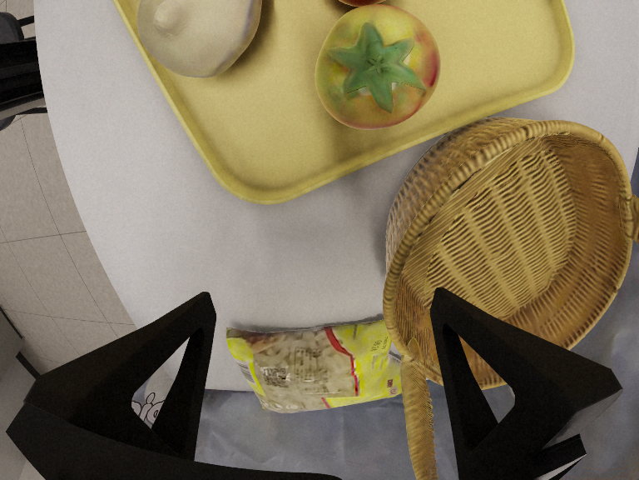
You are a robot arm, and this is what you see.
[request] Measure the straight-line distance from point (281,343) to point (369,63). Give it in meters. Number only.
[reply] 0.258
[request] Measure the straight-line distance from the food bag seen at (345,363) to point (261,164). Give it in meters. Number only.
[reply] 0.192
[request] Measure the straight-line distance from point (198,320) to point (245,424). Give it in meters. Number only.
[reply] 0.334
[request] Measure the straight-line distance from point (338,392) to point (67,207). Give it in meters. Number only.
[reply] 1.401
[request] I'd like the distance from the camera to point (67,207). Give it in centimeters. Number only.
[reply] 102.2
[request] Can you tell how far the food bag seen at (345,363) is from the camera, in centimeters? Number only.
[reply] 26.7
